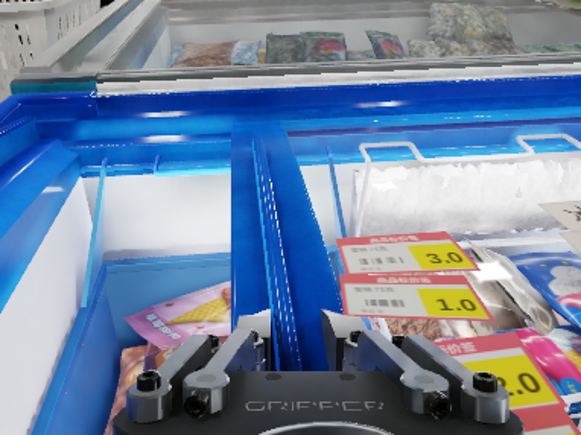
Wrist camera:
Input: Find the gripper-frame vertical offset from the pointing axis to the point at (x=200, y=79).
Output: up 164 mm
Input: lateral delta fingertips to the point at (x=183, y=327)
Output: left 111 mm
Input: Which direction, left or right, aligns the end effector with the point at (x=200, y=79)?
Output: left
